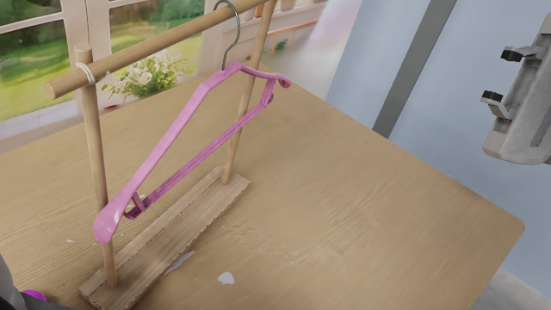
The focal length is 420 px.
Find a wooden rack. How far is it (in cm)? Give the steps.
Position in the image: (123, 273)
Endpoints: (90, 302), (234, 158)
Apparent size = sqrt((234 - 90)**2 + (302 - 158)**2) = 204 px
Actual size ~ 31.3 cm
Distance = focal length * actual size / apparent size = 420 * 31.3 / 204 = 64.4 cm
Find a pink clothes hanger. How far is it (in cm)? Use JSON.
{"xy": [107, 228], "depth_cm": 43.1}
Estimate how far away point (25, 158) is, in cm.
74.5
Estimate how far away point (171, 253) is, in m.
0.626
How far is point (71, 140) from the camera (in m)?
0.791
